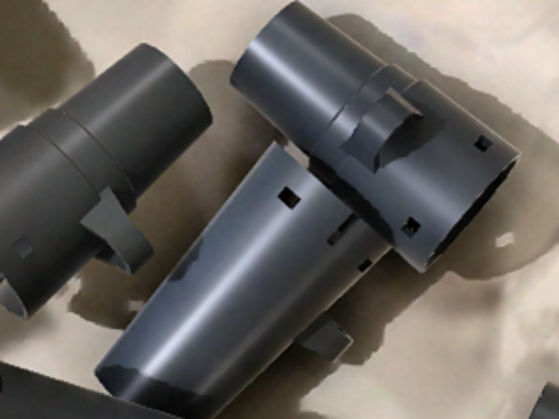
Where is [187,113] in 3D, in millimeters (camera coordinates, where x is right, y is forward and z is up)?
(-15, 339, 15)

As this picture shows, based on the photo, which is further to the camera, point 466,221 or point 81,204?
point 466,221

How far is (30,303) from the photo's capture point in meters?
0.329

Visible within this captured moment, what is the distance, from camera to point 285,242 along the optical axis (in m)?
0.334

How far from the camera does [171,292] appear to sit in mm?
339

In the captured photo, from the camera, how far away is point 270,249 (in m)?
0.334

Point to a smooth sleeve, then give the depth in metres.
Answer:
(258, 260), 0.334 metres

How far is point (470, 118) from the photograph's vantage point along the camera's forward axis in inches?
13.44

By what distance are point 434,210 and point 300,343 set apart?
3.2 centimetres

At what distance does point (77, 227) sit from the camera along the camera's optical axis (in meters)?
0.329

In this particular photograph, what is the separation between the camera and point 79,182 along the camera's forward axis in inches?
12.92

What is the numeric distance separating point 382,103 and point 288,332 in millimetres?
40

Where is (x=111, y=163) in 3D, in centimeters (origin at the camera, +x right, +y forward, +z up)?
(-2.6, 33.1, 0.7)

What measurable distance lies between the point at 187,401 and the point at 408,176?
5.0cm

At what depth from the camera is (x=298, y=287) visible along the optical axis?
33.5 cm
